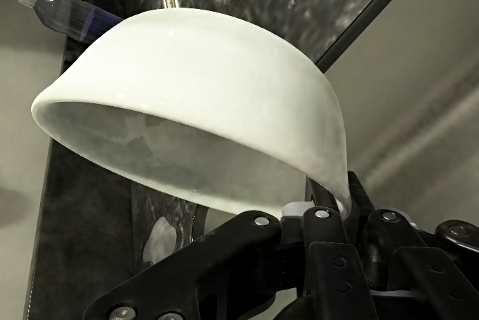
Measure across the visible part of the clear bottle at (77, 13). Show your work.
True size ≈ 5.6 cm
Opposite edges: (68, 35), (83, 1)
Apparent size = sqrt((83 - 68)^2 + (35 - 1)^2) = 37 px
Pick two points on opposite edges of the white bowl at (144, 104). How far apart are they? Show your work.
True size ≈ 8.6 cm
Opposite edges: (73, 63), (346, 154)
Apparent size = sqrt((346 - 73)^2 + (154 - 63)^2) = 288 px
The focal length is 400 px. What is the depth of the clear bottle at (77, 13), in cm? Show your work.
Distance from the camera = focal length * true size / apparent size = 400 * 5.6 / 37 = 60.5 cm
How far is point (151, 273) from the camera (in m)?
0.09
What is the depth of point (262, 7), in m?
0.40
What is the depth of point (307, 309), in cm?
8.7
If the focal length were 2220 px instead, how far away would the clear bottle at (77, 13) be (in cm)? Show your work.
Distance from the camera = focal length * true size / apparent size = 2220 * 5.6 / 37 = 336.0 cm
